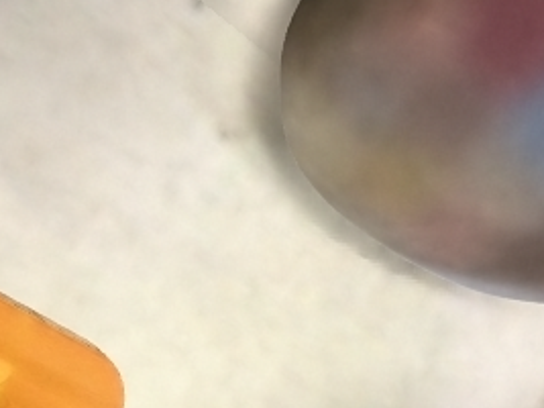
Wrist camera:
The photo places the rounded grey bag at x=504, y=88 at a depth of 37.6in.
The distance between the lens and the point at x=7, y=88 is 37.9in.
The photo places the point at x=487, y=280 at a depth of 41.7in.
Seen from the camera, the point at x=341, y=368 lies at a depth of 45.0in.
A straight line from the point at x=7, y=88 to the point at x=426, y=192 would be 12.3in long.
Between the point at x=56, y=5 and the point at x=394, y=262, the one closer to the camera is the point at x=56, y=5.
The distance between the lens and the point at x=194, y=384 is 42.6in.
